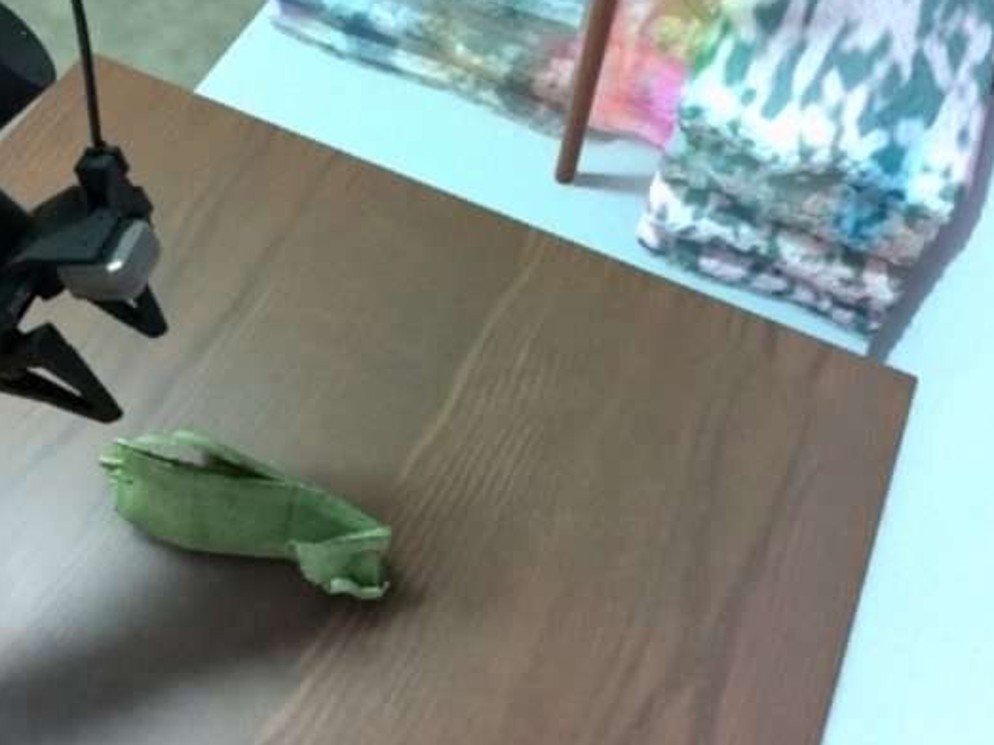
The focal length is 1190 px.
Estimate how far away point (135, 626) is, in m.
0.811
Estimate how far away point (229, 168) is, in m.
1.040
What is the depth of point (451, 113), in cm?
128.8
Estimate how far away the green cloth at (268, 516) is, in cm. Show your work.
Physical span ≈ 20.2 cm
Edge pixels: (99, 460), (383, 555)
Apparent span = sqrt((383 - 99)^2 + (555 - 460)^2) = 299 px
Distance = focal length * physical span / apparent span = 1190 * 20.2 / 299 = 80.4 cm
